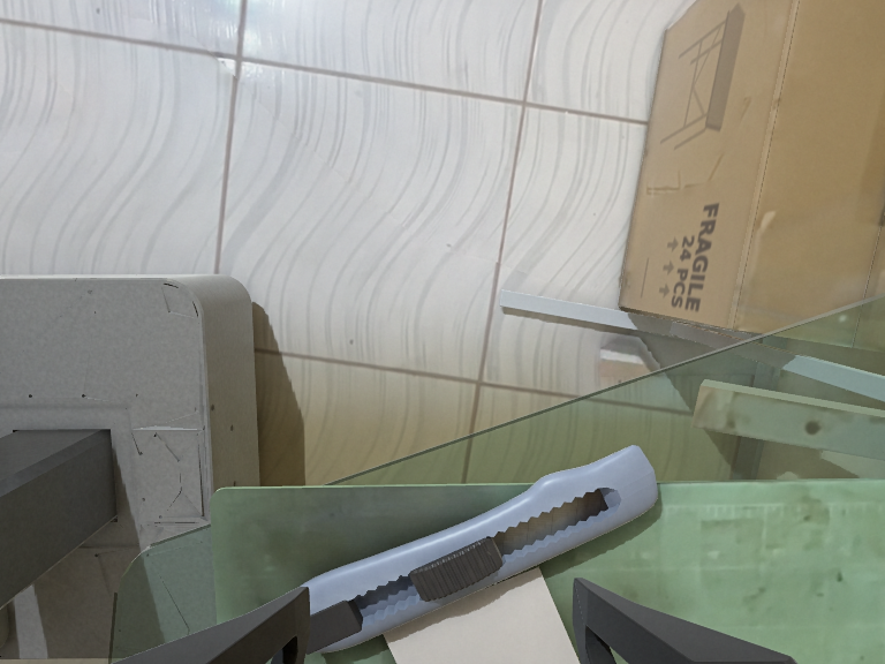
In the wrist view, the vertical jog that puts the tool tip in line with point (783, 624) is 4.5 centimetres down.
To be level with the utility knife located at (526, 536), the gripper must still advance 4.8 centimetres.
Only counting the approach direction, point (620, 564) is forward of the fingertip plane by 5.4 centimetres.
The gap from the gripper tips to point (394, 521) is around 5.7 centimetres.
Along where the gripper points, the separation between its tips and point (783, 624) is 5.3 centimetres.
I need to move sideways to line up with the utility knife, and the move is 3.2 centimetres right.
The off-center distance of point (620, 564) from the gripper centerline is 6.9 centimetres right.
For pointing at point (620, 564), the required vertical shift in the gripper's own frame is down.
